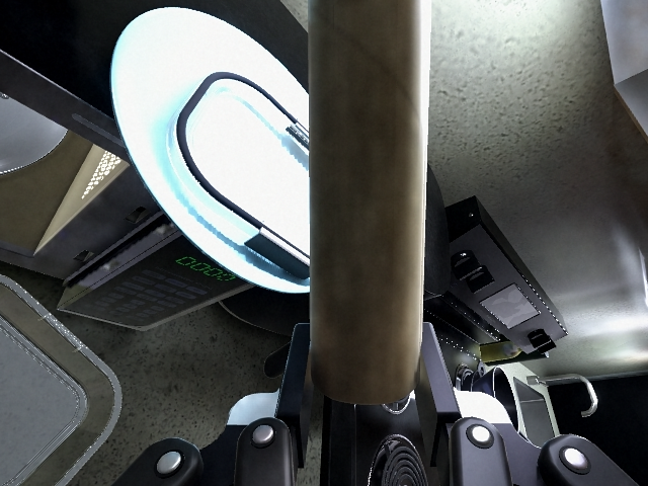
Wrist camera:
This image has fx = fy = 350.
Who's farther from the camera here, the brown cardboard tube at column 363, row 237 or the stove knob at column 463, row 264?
The stove knob.

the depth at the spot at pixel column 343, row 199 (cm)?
9.0 centimetres.

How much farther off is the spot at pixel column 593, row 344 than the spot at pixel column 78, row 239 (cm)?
120.7 centimetres.

